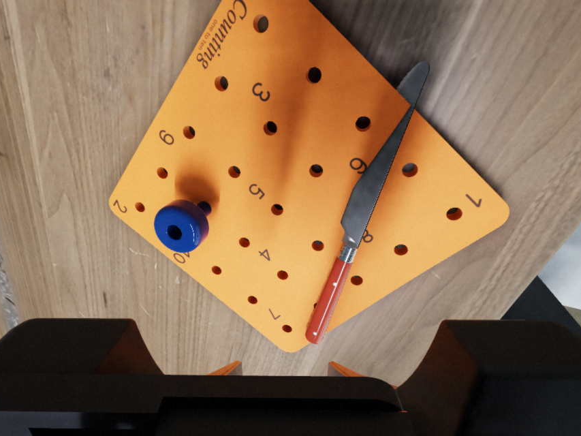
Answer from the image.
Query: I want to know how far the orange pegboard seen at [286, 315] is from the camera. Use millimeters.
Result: ~259 mm
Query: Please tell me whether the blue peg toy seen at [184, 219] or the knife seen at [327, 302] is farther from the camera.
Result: the knife
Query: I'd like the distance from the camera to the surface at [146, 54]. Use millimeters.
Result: ~197 mm
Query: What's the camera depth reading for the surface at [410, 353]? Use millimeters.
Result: ~264 mm
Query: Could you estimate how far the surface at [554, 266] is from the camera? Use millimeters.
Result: ~725 mm
